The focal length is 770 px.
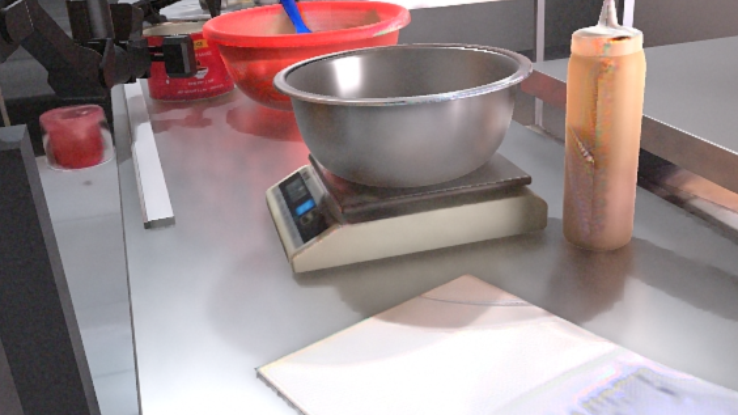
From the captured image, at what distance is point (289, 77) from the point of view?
2.446ft

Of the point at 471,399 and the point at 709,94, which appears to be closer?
the point at 471,399

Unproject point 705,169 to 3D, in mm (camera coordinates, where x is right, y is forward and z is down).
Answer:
(310, 704, -35)

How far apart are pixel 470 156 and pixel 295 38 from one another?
19.09 inches

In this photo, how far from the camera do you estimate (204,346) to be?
60.0 cm

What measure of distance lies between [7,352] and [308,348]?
2.802 feet

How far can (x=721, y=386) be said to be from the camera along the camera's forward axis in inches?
19.12

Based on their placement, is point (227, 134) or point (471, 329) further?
point (227, 134)

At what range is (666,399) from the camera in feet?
1.59

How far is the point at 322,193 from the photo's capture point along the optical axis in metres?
0.76

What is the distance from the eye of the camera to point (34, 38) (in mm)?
932

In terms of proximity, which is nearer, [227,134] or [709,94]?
[709,94]

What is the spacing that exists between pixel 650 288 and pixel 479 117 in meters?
0.20

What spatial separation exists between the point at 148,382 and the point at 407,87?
0.43 meters

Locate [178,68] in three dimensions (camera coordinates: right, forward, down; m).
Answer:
(-0.290, 1.195, -0.211)

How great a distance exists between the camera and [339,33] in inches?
43.00

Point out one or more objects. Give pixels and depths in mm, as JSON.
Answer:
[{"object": "metal rail", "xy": [144, 148], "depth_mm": 1041}, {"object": "orange squeeze bottle", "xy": [605, 108], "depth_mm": 648}, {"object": "steel mixing bowl", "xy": [401, 98], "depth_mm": 626}]

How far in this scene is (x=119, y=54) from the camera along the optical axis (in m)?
1.14
